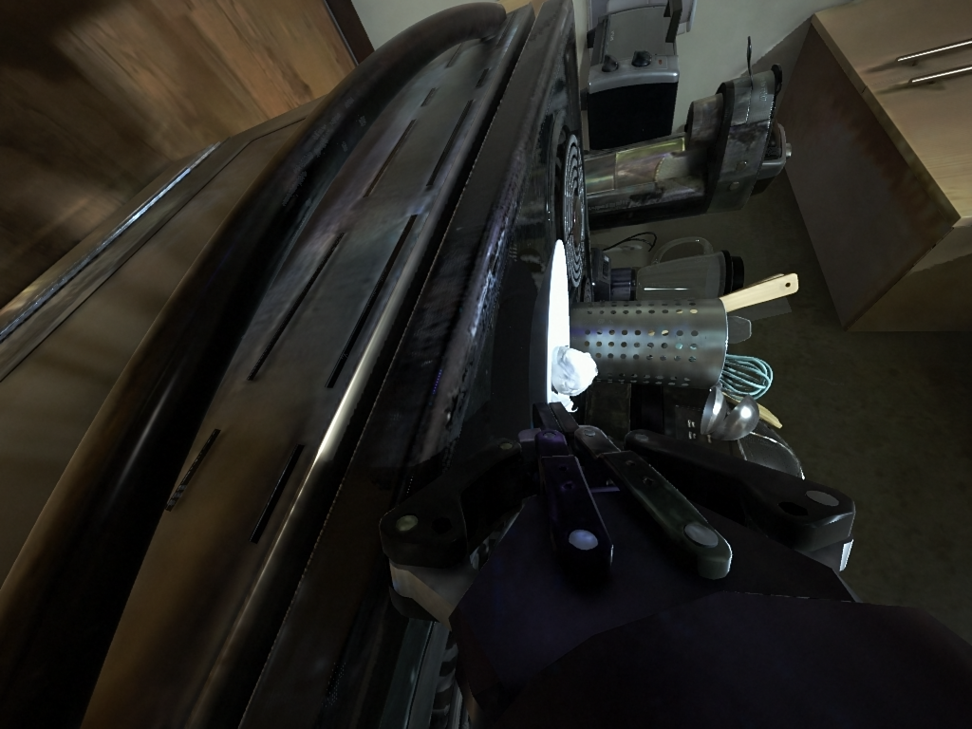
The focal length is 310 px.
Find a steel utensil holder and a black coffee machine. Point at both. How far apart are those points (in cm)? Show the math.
Steel utensil holder: pixel (637, 364), depth ≈ 39.1 cm
Black coffee machine: pixel (638, 182), depth ≈ 57.0 cm
Difference in the image plane ≈ 35.2 cm
Depth difference = 57.0 - 39.1 = 17.9 cm
Straight-line distance = √(difference in the image plane² + depth difference²) = √(35.2² + 17.9²) = 39.5 cm
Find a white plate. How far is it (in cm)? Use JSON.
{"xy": [555, 325], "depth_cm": 32.8}
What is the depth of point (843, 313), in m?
0.70
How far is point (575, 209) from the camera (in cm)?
39.1
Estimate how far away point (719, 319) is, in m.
0.35
